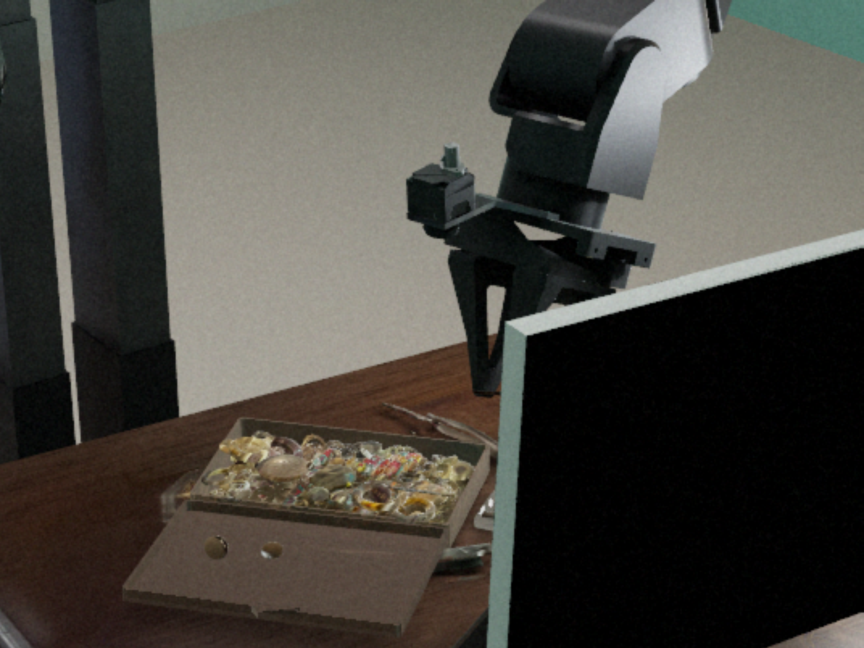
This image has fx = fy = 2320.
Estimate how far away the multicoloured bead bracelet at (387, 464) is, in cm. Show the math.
Actual size ≈ 3.8 cm
Opposite edges: (356, 468), (426, 460)
Size in the image = √((426 − 356)² + (468 − 460)²) = 70 px
Depth = focal length × actual size / size in the image = 2320 × 3.8 / 70 = 125.9 cm
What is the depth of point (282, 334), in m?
3.173
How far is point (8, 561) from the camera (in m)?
1.208
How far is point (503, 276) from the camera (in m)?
1.223
